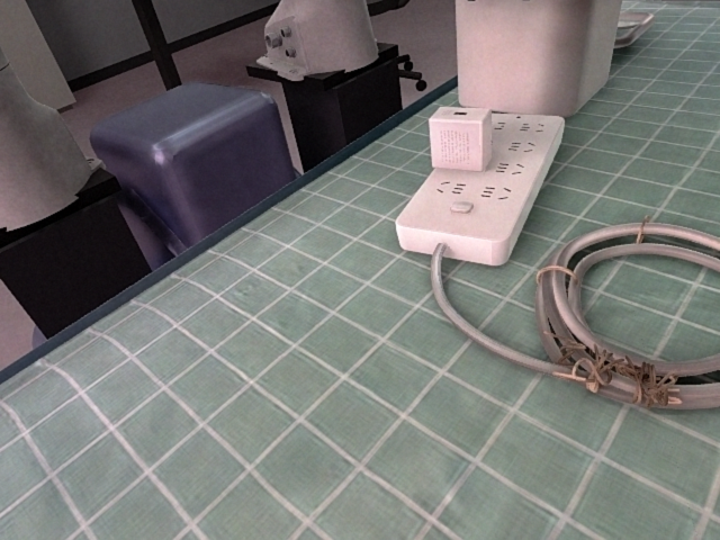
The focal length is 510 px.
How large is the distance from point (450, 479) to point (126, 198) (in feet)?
2.026

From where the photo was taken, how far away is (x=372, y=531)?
24.4 cm

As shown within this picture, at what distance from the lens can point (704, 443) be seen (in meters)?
0.252

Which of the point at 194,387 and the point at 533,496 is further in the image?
the point at 194,387

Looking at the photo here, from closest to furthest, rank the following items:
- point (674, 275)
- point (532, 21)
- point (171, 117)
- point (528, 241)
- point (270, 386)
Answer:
point (270, 386)
point (674, 275)
point (528, 241)
point (532, 21)
point (171, 117)

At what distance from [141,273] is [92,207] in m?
0.106

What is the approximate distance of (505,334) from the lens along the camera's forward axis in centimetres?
32.8

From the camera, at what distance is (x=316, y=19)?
73.9 centimetres

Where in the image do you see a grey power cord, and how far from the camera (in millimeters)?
(495, 348), 313 millimeters

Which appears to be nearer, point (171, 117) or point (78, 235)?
point (78, 235)

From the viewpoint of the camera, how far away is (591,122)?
0.543 metres

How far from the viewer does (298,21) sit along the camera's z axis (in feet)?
2.430

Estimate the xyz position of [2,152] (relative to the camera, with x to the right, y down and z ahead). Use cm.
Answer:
(-35.7, -11.8, 50.5)

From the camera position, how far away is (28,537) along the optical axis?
26.9 cm

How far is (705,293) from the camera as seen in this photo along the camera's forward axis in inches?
12.97

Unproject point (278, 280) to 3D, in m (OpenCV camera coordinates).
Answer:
(-0.066, 0.009, 0.410)

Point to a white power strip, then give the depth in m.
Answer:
(513, 180), 0.424 m

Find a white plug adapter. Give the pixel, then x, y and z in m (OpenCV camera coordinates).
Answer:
(451,136), at (0.078, -0.114, 0.432)

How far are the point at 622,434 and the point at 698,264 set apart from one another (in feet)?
0.522

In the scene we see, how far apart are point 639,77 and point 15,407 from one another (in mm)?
718
